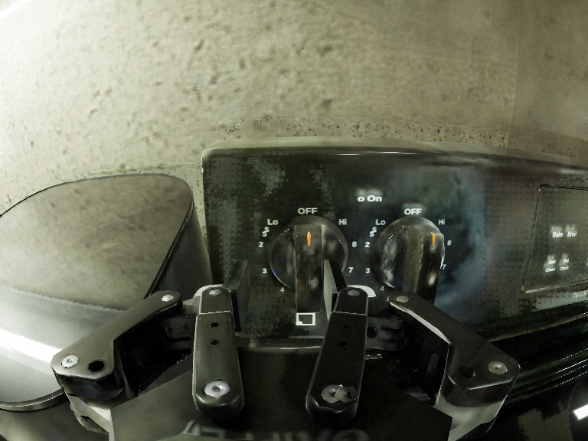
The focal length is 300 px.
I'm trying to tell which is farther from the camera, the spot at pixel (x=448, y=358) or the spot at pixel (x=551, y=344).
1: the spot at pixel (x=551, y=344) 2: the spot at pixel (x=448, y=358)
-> 1
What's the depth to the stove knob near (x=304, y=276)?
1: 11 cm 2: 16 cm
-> 2
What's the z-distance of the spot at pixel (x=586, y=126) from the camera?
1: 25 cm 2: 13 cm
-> 1
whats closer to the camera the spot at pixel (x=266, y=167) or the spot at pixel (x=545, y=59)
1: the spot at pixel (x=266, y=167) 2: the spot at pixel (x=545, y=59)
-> 1
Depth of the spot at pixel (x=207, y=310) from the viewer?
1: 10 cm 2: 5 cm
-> 1
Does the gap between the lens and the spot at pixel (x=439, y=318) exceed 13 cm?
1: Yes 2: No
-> 2
